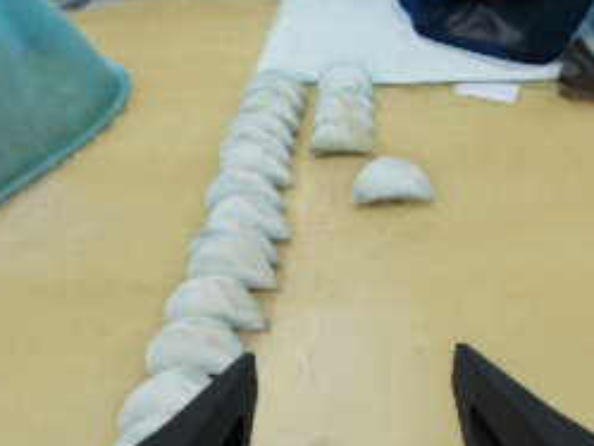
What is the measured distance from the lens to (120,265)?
0.706 feet

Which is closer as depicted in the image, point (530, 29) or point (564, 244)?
point (564, 244)

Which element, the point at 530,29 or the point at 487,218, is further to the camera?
the point at 530,29

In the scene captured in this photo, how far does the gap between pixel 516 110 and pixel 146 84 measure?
288mm

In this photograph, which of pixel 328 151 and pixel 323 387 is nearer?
pixel 323 387

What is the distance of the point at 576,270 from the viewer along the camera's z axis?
0.544 ft

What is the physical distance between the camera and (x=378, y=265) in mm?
187

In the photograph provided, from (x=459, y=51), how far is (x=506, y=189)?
15.0 cm

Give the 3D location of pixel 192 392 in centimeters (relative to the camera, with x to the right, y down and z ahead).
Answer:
(-3.5, 6.1, 14.9)

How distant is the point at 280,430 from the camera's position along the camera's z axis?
15.4 cm

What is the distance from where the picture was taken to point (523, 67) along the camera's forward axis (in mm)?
259

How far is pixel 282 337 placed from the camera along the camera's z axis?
6.91 inches

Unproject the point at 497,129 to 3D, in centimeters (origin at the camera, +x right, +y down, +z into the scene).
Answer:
(14.0, -6.4, 23.1)

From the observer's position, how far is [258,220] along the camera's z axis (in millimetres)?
201

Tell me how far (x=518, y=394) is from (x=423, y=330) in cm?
9.9

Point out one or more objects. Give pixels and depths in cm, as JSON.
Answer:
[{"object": "white paper sheet", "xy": [344, 10], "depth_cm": 35.1}, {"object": "folded dumpling", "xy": [347, 134], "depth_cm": 22.9}]

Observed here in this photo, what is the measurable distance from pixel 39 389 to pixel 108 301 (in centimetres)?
4.2

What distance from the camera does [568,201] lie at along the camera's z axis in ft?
0.619
